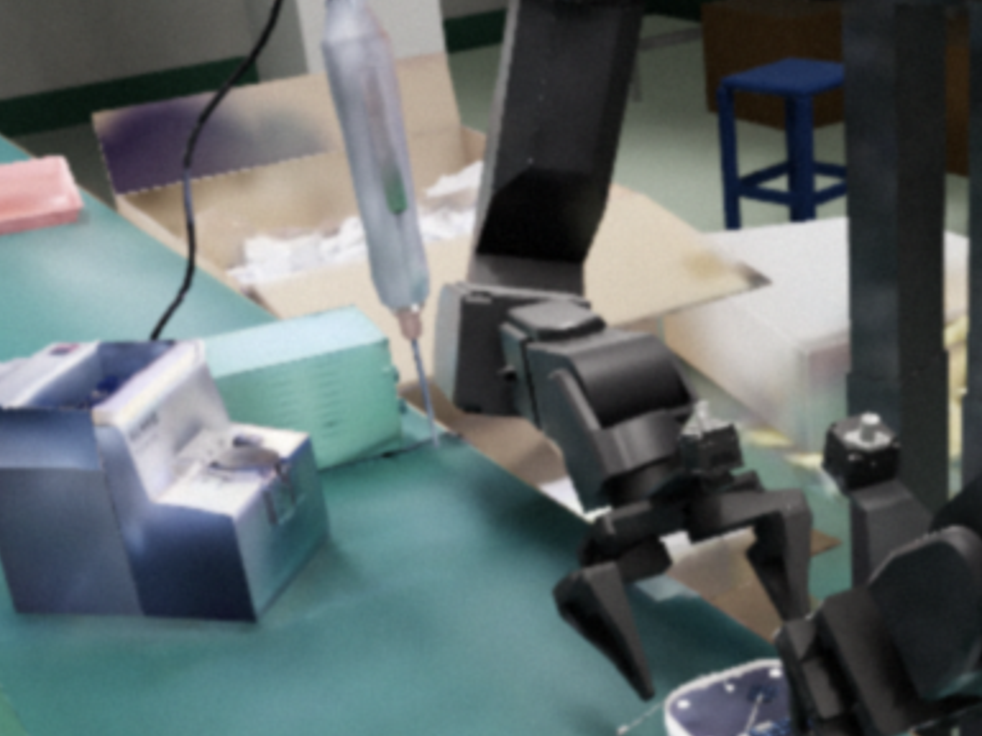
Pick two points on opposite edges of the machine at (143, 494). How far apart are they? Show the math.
Actual size ≈ 20.4 cm
Edge pixels: (143, 340), (143, 615)
Size in the image = 615 - 340 = 275 px
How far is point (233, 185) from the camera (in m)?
2.318
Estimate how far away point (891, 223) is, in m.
1.122
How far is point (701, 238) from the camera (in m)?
2.004
